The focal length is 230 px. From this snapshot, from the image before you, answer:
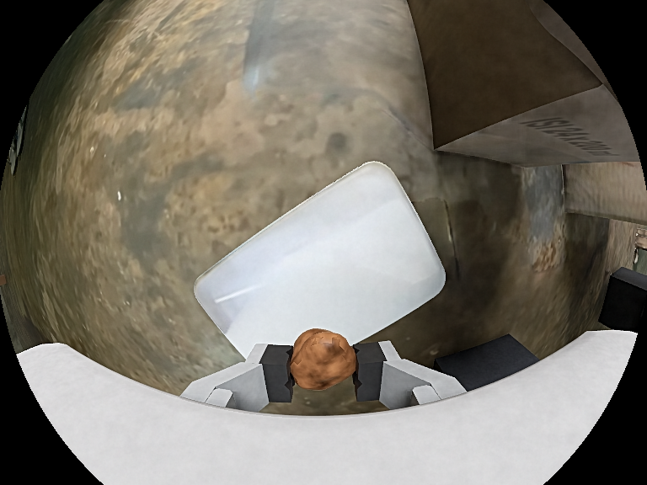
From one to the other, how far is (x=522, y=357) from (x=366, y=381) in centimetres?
30.6

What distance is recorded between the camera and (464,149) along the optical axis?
185 mm

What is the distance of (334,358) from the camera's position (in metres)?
0.069

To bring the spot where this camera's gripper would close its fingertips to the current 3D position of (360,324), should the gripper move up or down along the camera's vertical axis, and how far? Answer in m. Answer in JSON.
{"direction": "down", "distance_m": 0.021}

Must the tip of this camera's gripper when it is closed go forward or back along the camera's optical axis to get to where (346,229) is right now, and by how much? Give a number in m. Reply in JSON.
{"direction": "forward", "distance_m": 0.079}

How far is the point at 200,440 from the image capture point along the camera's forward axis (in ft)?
0.075

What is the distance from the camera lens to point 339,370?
0.070 meters

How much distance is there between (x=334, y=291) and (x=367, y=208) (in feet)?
0.224

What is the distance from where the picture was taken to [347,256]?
16.7 cm

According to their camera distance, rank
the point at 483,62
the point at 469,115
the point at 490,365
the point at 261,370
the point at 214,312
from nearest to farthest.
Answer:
the point at 261,370, the point at 483,62, the point at 469,115, the point at 214,312, the point at 490,365

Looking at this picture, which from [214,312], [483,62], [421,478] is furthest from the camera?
[214,312]

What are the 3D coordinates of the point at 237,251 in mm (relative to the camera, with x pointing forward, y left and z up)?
(167, 67, -7)

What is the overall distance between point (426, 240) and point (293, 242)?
0.102 m

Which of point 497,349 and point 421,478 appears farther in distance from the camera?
point 497,349

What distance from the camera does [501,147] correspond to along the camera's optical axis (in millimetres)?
152

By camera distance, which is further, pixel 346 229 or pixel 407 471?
pixel 346 229

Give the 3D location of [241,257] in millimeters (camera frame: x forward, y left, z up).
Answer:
(168, 64, -12)

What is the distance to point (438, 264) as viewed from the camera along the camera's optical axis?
16.7 centimetres

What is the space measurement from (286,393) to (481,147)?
242 millimetres

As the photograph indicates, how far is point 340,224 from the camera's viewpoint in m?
0.162

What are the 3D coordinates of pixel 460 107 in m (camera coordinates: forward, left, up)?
(0.142, -0.115, 0.114)

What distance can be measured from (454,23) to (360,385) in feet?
0.861

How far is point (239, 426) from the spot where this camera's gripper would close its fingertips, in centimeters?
6.0

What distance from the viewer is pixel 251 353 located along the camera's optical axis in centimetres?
7.1

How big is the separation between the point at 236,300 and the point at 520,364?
34.8 cm

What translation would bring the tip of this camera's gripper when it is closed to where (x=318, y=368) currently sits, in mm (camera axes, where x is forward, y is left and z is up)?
(-15, 2, 4)

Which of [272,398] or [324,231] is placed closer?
[272,398]
